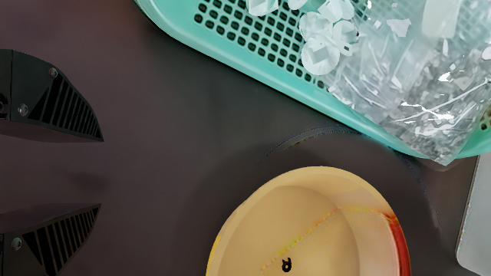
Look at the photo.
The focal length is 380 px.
Operator: How far laterally do the gripper fingers have to travel to be aligned with the white housing at (x=324, y=59)?
Robot: right 13.6 cm
Operator: With respect to the TCP, which is closer, the point at (x=370, y=253) or the point at (x=287, y=82)?
Robot: the point at (x=287, y=82)
Operator: Shift needed to aim at the point at (x=318, y=59), excluding any forward motion?
Robot: right 13.0 cm, up 10.6 cm
Operator: Camera frame question: should the TCP go up or down to point at the white housing at (x=324, y=59)?
Robot: up
Operator: Camera distance of the white housing at (x=324, y=59)?
Robot: 37.0 cm
Operator: gripper pushed 40 cm where it points... still short of the point at (x=318, y=59)? Return a boolean.
Robot: false
